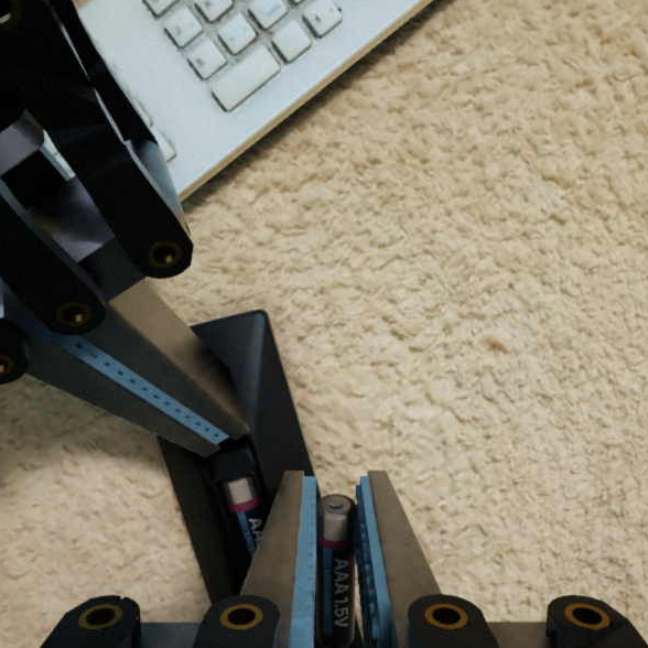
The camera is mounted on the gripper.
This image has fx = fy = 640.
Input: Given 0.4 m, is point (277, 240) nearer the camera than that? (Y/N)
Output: Y
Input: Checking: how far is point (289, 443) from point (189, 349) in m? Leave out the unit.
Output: 0.050
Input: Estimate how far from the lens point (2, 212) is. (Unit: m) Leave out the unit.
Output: 0.097
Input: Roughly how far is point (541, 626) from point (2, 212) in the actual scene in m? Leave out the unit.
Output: 0.103
